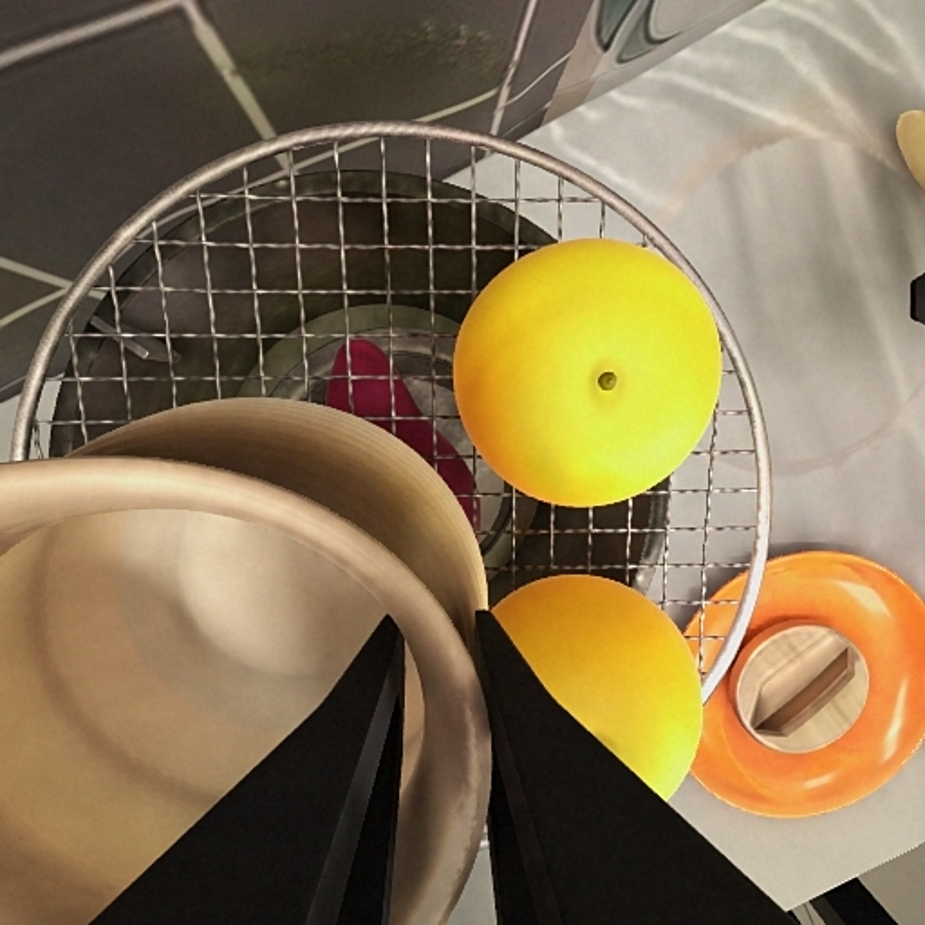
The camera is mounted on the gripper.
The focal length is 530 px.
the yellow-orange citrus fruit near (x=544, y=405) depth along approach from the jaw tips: 1.6in.
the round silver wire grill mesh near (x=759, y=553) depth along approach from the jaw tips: 2.8in.
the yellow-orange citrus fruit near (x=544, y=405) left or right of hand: Right.
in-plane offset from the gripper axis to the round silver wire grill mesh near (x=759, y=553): 4.5in right / 1.4in down.
